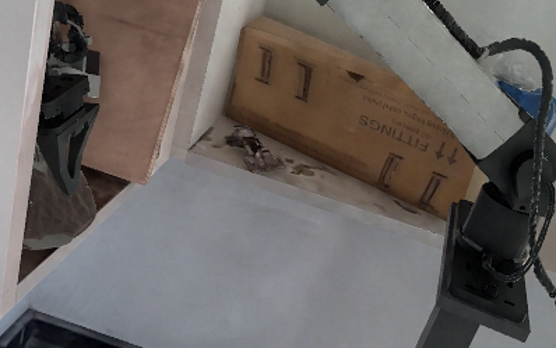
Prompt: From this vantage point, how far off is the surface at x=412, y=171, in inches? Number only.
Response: 31.2

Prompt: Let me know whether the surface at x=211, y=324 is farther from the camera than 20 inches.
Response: yes

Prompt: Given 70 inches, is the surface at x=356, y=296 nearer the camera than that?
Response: yes

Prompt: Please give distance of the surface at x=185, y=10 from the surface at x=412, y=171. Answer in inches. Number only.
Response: 13.8

